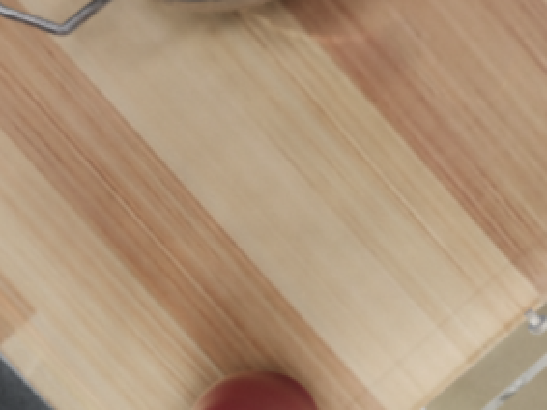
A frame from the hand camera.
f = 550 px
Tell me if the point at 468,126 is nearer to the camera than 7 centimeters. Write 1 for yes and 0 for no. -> 0
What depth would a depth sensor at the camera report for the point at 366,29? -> 16.6 centimeters
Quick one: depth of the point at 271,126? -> 17.0 centimeters
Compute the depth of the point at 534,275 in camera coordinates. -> 16.5 centimeters
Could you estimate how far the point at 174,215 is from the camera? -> 17.4 centimeters
